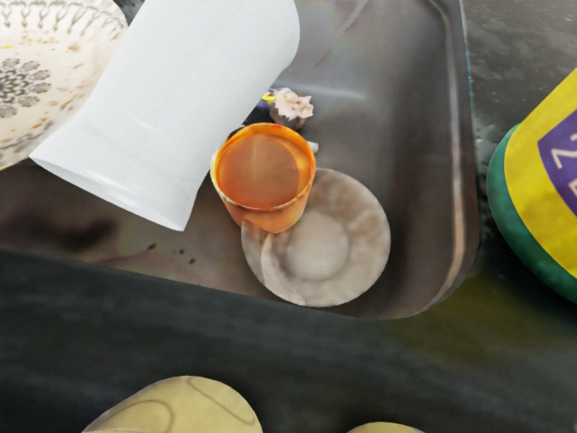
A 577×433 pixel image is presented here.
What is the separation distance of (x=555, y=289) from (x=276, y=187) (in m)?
0.193

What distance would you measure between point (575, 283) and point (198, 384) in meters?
0.147

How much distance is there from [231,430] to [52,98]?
0.339 meters

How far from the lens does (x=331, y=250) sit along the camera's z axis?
290mm

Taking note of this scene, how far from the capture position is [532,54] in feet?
0.662

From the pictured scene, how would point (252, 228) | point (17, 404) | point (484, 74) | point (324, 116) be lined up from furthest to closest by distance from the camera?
point (324, 116) > point (252, 228) > point (484, 74) > point (17, 404)

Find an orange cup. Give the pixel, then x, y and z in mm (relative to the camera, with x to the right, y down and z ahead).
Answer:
[249, 173], at (-36, -39, 266)

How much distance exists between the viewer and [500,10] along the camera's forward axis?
0.223 m

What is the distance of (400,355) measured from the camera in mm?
121

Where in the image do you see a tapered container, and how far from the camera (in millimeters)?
[194, 47], 226 millimeters

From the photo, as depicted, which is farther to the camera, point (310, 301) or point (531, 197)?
point (310, 301)

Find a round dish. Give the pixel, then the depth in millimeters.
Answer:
(347,228), 298 millimeters

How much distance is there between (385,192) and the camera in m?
0.316

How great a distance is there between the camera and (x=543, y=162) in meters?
0.113

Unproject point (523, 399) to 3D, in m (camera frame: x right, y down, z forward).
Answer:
(0.092, 0.072, 0.115)

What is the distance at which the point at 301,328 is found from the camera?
125 millimetres

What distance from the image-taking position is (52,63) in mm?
302

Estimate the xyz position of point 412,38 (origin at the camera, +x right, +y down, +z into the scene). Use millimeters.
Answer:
(124, -179, 294)

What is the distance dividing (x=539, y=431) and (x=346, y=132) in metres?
0.313

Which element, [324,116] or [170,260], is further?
[324,116]
